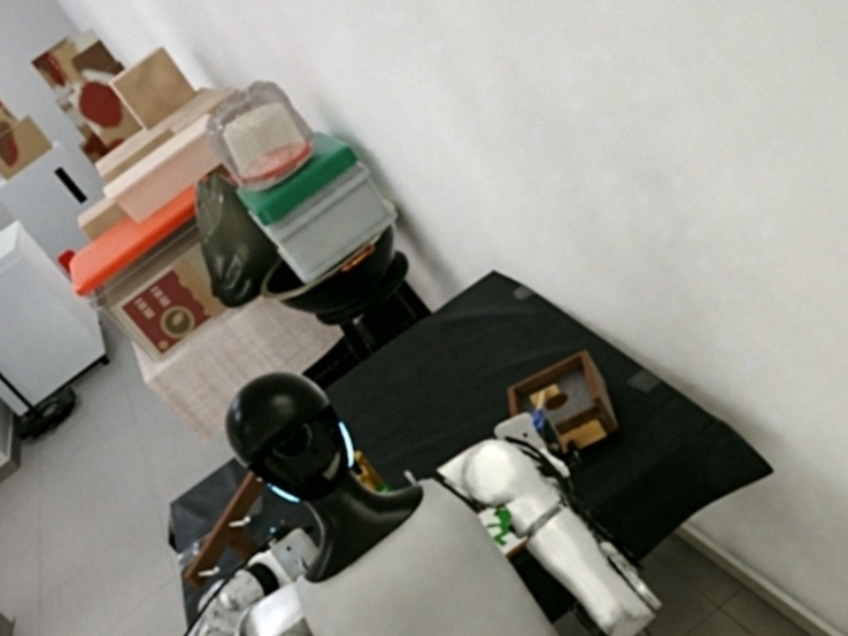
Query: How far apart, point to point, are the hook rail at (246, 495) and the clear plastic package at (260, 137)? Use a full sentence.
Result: The distance from the hook rail at (246, 495) to the clear plastic package at (260, 137) is 1.18 m.
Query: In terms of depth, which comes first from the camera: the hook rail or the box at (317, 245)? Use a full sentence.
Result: In the comparison between the hook rail and the box at (317, 245), the closer to the camera is the hook rail.
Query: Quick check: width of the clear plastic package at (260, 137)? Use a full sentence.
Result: For the clear plastic package at (260, 137), the width is 0.23 m.
